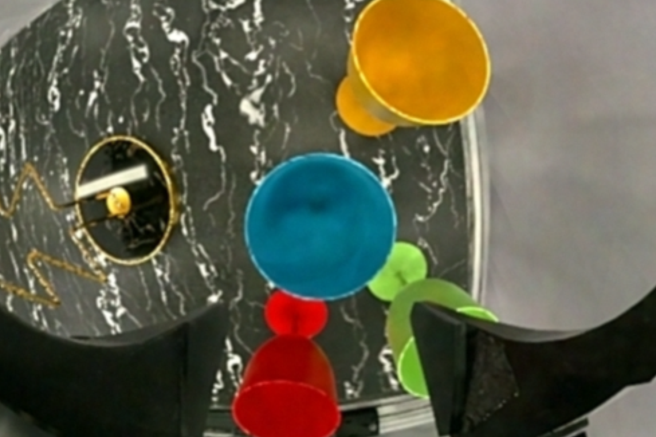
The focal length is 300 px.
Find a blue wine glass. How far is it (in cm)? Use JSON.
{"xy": [330, 212], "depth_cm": 25.6}
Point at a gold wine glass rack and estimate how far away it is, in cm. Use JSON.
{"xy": [125, 173], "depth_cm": 28.9}
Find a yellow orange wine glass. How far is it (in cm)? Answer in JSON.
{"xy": [409, 58], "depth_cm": 20.6}
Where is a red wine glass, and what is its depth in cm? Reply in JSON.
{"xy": [301, 398], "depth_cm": 25.8}
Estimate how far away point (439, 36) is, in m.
0.17
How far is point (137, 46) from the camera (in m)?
0.27
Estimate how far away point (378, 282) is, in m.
0.34
